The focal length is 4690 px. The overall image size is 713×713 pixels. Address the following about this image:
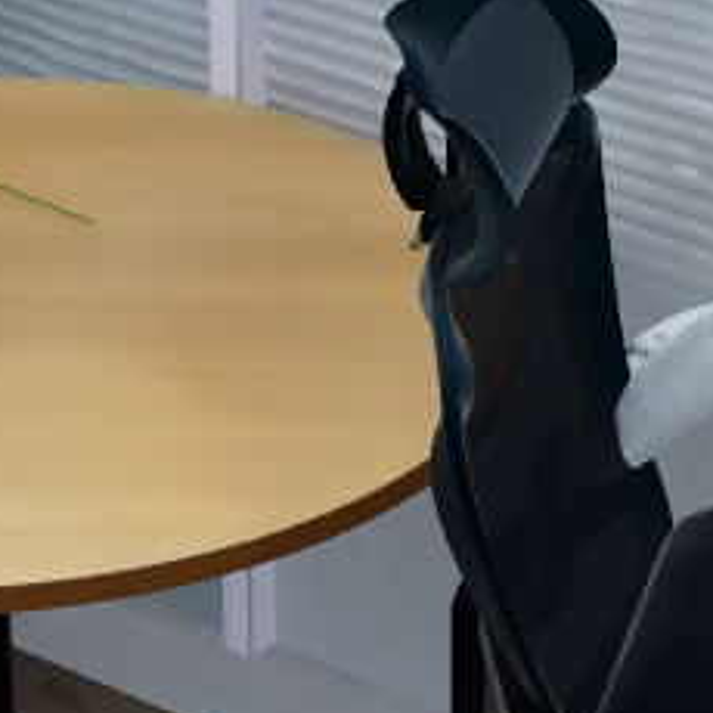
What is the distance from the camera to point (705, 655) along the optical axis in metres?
3.686

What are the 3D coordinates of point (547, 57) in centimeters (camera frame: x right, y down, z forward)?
(15.0, -23.5, 367.8)

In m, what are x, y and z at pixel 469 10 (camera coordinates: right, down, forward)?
(0.088, -0.269, 3.645)

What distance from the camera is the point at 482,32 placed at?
3.615 m

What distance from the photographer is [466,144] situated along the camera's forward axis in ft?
11.386

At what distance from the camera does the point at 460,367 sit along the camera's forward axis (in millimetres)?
3450

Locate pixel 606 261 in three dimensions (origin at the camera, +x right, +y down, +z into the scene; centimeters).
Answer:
(20.9, -7.9, 392.7)

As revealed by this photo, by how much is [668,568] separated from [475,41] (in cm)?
51.1

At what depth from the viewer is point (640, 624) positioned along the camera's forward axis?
3.777 meters

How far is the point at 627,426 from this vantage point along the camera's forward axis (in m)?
3.924

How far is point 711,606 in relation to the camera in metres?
3.756

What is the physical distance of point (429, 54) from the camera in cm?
356.0

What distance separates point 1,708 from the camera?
13.902 ft
